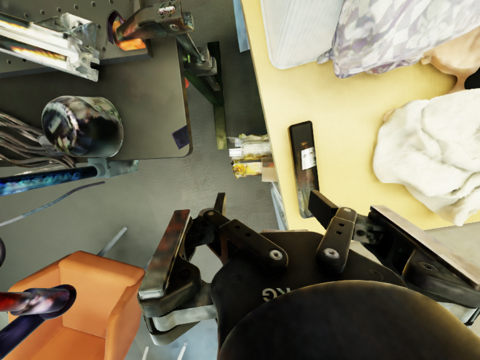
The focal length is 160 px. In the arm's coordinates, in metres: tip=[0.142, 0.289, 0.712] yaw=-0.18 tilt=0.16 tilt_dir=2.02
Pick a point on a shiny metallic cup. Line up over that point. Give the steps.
Shiny metallic cup: at (87, 126)
Where the gripper would land: (255, 155)
Error right in the image ~ -0.230 m
Error up in the image ~ 0.083 m
Image right, in the arm's axes = (cos(yaw), sin(yaw)) = (cos(-0.18), sin(-0.18)) = (0.984, -0.179)
Image up, in the arm's axes = (-sin(yaw), cos(yaw)) = (0.179, 0.984)
Move = error right * image right + error up * image up = -0.230 * (0.984, -0.179) + 0.083 * (0.179, 0.984) = (-0.211, 0.123) m
New position = tip + move = (0.142, 0.289) + (-0.211, 0.123) = (-0.069, 0.412) m
Length of the move = sqrt((-0.211)**2 + 0.123**2) = 0.244 m
Lined up before moving (within 0.02 m)? 0.244 >= 0.02, so no
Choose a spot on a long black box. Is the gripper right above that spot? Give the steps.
Long black box: at (302, 132)
Where the gripper would land: (255, 155)
Error right in the image ~ 0.081 m
Error up in the image ~ 0.076 m
Image right, in the arm's axes = (cos(yaw), sin(yaw)) = (cos(-0.18), sin(-0.18)) = (0.984, -0.179)
Image up, in the arm's axes = (-sin(yaw), cos(yaw)) = (0.179, 0.984)
Move = error right * image right + error up * image up = 0.081 * (0.984, -0.179) + 0.076 * (0.179, 0.984) = (0.093, 0.060) m
New position = tip + move = (0.142, 0.289) + (0.093, 0.060) = (0.235, 0.349) m
Length of the move = sqrt(0.093**2 + 0.060**2) = 0.111 m
Lined up (within 0.02 m)? 0.111 >= 0.02, so no
